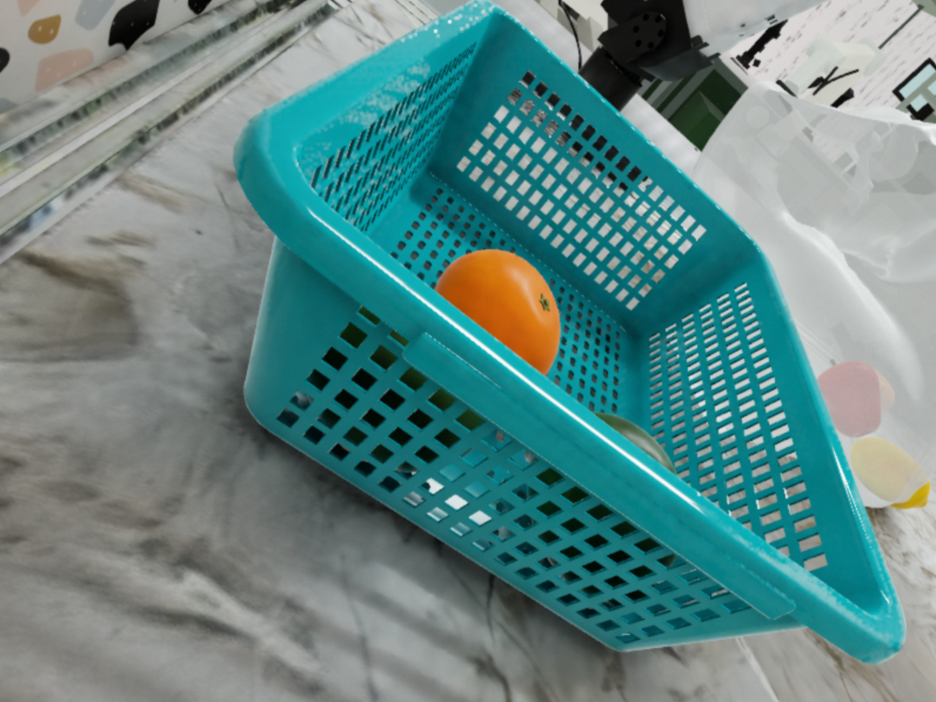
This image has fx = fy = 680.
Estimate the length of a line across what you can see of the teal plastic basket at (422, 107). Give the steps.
Physical size ≈ 23.4 cm
Opposite edges: (267, 108), (867, 663)
Size in pixels = √((867 - 267)² + (663 - 108)²) = 817 px
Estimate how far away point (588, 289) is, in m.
0.50
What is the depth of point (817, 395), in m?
0.34
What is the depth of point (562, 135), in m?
0.75
